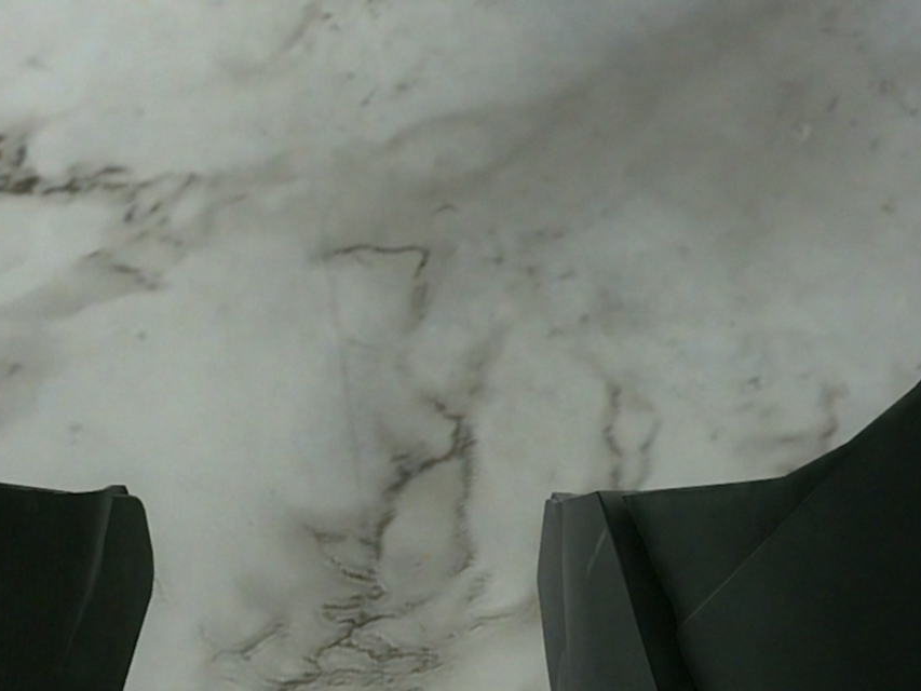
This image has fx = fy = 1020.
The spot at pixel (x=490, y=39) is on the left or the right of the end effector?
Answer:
Right.
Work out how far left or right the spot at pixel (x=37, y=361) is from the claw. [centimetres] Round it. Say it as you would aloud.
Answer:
Left by five centimetres.
